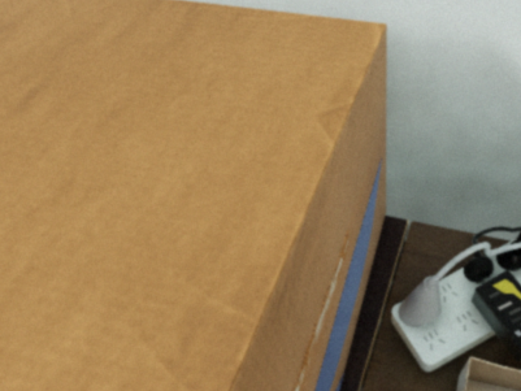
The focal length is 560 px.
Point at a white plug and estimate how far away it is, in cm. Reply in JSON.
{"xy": [420, 303], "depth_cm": 56.9}
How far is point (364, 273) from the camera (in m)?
0.602
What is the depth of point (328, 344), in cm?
46.6
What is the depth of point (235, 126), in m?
0.360
